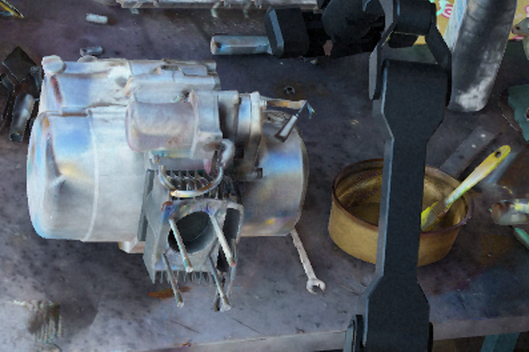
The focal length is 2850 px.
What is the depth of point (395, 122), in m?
3.029
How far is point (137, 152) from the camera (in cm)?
307.8
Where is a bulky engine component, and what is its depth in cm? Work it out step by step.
Pixel: (96, 143)
Edges: (26, 162), (304, 197)
Size in the image = √((304 - 26)² + (197 - 162)²) = 280 px
Physical size ≈ 30.7 cm
Depth = focal length × physical size / size in the image = 2850 × 30.7 / 280 = 312.5 cm
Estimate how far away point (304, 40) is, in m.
3.370
